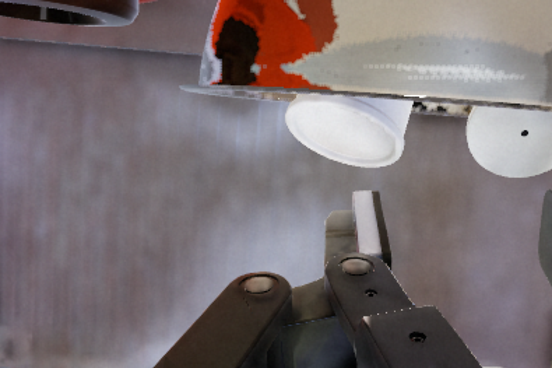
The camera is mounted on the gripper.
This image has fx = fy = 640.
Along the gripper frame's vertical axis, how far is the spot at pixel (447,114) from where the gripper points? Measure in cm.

1.8 down

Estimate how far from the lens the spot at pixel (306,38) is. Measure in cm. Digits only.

17.7

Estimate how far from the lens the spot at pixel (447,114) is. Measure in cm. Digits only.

33.5

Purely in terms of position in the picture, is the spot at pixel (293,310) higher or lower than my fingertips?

lower

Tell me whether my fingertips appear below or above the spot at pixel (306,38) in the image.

below

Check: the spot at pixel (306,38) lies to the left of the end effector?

yes

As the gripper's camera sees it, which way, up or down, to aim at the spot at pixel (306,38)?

up

